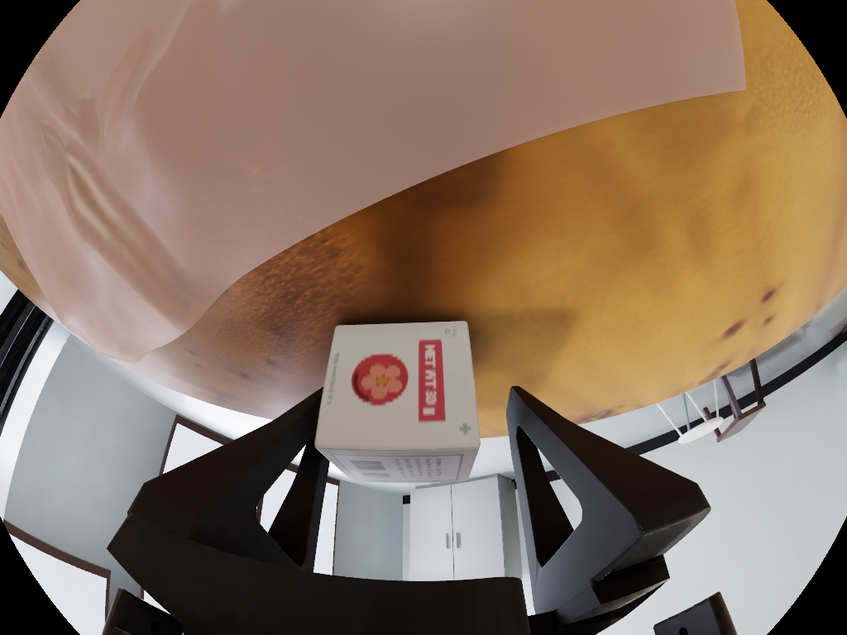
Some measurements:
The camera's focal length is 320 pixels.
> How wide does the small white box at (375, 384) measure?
44 millimetres.
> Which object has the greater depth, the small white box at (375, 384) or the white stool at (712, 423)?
The white stool.
